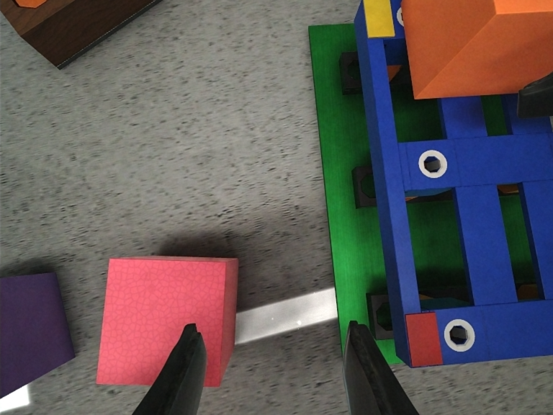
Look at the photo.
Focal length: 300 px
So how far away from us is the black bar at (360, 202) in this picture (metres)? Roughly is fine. 0.20 metres
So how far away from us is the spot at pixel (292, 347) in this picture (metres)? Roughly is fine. 0.20 metres
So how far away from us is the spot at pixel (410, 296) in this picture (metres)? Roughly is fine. 0.15 metres
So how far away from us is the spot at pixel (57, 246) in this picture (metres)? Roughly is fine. 0.21 metres
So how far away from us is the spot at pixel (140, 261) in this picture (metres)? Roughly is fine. 0.15 metres
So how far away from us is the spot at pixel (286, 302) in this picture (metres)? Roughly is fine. 0.21 metres
